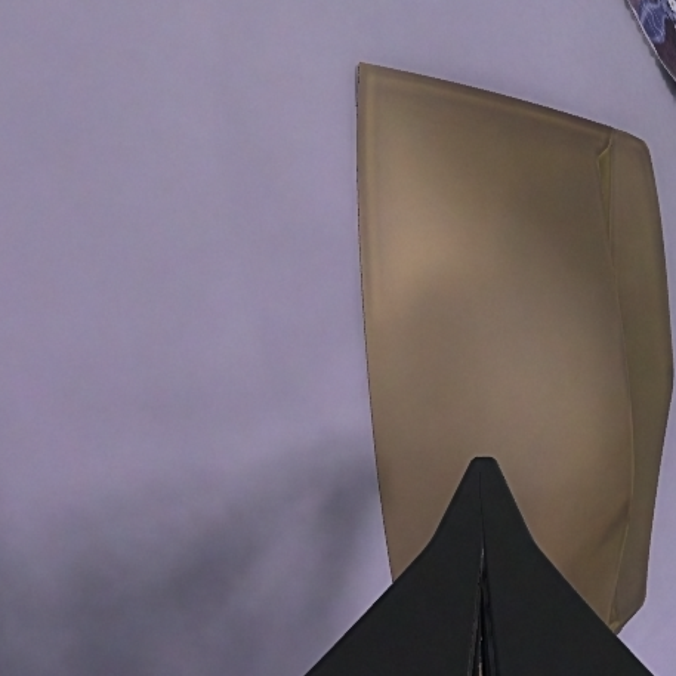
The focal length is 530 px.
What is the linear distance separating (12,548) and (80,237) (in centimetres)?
6.4

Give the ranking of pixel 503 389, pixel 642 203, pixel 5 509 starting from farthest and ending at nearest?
pixel 642 203 > pixel 503 389 > pixel 5 509

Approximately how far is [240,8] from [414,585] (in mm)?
126

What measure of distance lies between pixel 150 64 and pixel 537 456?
5.85 inches

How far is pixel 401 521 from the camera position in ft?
0.45

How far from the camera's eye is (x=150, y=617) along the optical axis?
106 millimetres

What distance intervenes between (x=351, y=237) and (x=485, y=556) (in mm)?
86

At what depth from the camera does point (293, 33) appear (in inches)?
4.76

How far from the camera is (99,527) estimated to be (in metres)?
0.10

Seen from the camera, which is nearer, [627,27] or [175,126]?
[175,126]

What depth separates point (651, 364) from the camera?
0.20 m

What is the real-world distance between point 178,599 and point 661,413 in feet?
0.68

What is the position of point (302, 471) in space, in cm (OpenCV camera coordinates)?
(-0.9, 3.1, 12.6)

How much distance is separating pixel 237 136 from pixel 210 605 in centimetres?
10.6

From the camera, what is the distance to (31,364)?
97 millimetres

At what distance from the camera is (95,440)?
4.05 inches

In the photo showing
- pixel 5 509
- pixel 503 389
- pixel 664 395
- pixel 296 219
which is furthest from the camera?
pixel 664 395

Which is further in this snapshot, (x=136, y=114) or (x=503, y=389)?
(x=503, y=389)

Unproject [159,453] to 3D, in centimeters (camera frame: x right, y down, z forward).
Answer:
(-3.9, 2.4, 10.9)

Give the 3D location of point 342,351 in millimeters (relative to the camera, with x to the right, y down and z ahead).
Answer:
(1, 3, 131)

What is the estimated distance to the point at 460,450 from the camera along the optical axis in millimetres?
145

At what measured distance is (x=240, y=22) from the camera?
0.11 m

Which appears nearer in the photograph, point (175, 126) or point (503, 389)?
point (175, 126)
